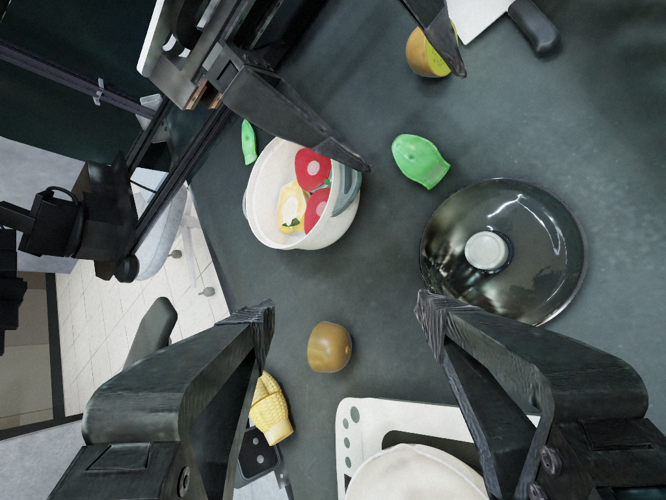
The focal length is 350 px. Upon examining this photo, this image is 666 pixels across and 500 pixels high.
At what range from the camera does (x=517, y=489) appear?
3.32 inches

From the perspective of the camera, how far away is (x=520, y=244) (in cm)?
23.7

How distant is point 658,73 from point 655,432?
250mm

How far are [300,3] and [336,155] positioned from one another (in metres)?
0.30

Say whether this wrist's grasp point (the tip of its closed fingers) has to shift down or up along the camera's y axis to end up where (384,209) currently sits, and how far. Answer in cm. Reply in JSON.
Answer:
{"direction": "up", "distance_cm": 6.1}

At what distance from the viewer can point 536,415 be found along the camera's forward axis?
214 millimetres

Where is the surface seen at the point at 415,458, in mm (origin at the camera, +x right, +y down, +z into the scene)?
(57, 144, 239)

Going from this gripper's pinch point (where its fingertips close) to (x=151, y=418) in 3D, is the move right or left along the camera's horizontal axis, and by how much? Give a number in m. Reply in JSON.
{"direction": "left", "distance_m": 0.041}

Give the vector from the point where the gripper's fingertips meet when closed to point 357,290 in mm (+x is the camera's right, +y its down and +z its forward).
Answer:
(18, 16, 183)

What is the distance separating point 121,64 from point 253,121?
0.56 meters

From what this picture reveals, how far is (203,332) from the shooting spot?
0.11m

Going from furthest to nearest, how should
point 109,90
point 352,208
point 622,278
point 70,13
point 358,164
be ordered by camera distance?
1. point 109,90
2. point 70,13
3. point 352,208
4. point 622,278
5. point 358,164

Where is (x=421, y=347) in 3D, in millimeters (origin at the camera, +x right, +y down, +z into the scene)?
(73, 81, 287)

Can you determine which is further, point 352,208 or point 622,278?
point 352,208

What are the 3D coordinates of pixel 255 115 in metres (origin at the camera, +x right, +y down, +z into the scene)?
(-0.038, -0.065, 0.168)

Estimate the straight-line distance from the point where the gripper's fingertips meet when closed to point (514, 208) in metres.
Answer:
0.16

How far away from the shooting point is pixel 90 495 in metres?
0.06

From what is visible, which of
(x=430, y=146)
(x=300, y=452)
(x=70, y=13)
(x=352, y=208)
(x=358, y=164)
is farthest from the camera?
(x=70, y=13)

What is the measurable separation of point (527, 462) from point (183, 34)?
205 mm

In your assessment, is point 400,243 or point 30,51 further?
point 30,51

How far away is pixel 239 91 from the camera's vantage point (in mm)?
162

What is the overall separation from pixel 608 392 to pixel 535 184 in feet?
0.69

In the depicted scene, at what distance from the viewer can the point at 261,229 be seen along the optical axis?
0.35 meters

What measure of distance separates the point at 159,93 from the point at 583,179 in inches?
26.51

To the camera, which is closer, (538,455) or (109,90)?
(538,455)

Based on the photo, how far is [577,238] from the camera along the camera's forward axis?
222mm

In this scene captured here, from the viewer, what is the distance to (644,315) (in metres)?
0.21
